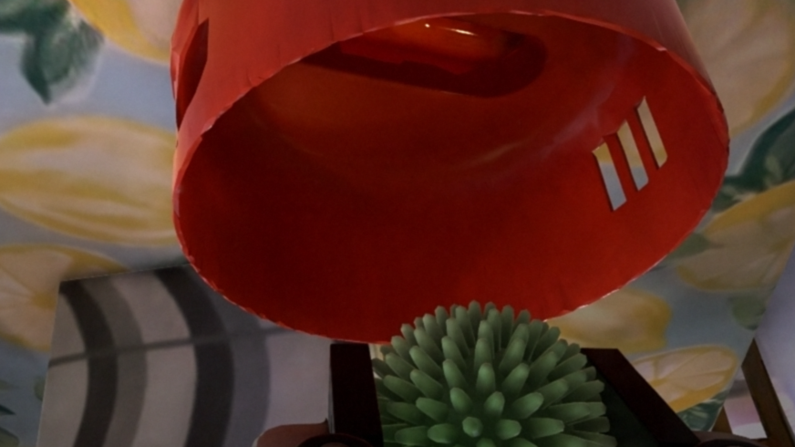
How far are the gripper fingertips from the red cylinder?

9.6 centimetres

